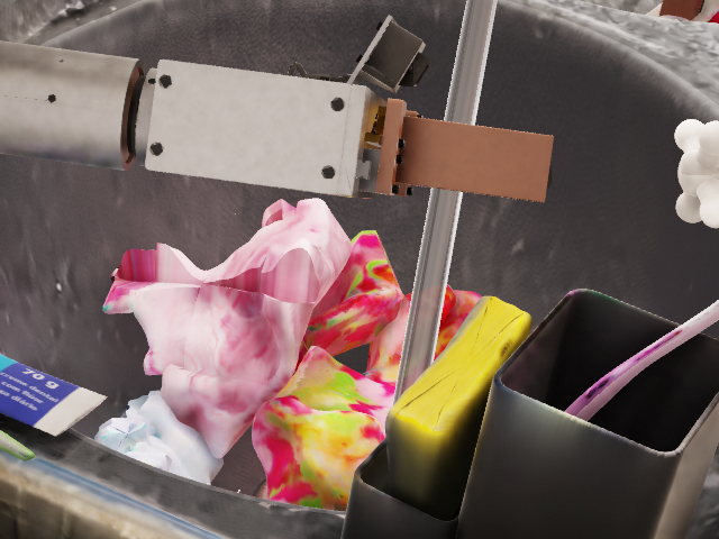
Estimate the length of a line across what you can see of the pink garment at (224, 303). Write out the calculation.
True size ≈ 13.5 cm
Endpoints: (153, 375), (325, 203)
Apparent size = sqrt((325 - 153)^2 + (375 - 203)^2) = 243 px
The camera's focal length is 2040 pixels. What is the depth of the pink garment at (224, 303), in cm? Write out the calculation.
Distance = focal length * true size / apparent size = 2040 * 13.5 / 243 = 113.3 cm
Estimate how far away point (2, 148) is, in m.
0.868
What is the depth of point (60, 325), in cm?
114.3
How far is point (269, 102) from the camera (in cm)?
79.7
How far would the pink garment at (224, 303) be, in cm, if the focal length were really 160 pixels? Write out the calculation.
Distance = focal length * true size / apparent size = 160 * 13.5 / 243 = 8.9 cm
